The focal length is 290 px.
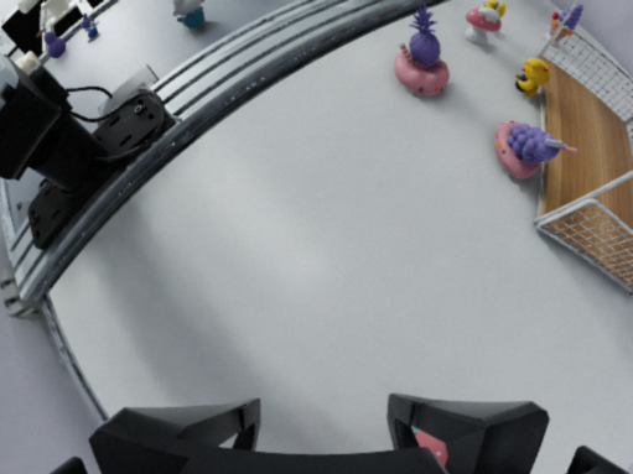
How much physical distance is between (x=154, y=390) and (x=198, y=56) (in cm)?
35.5

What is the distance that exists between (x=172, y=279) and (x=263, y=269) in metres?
0.080

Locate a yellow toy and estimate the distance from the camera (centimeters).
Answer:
[535, 74], 22.7 centimeters

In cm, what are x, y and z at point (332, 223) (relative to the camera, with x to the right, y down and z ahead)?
(1.3, -1.1, 22.9)

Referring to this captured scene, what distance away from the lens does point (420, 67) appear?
251 mm

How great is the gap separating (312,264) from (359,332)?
0.208 ft

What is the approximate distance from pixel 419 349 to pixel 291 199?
0.158 m

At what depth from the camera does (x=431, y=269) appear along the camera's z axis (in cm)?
21.6

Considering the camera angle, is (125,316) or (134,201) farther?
(134,201)

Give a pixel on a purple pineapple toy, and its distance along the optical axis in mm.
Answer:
(419, 66), 251 mm

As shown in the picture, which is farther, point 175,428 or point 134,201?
point 134,201

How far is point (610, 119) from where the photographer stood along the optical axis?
9.62 inches

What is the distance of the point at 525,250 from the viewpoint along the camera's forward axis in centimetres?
21.7

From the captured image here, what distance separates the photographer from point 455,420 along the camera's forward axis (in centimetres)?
5.5

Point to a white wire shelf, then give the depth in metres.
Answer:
(585, 202), 0.150 metres

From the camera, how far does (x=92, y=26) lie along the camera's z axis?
1.065 ft

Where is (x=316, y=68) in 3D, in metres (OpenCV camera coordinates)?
(0.000, -0.183, 0.276)

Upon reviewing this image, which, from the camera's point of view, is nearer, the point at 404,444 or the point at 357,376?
the point at 404,444

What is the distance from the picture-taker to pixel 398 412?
0.310ft

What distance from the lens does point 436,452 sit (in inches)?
5.24
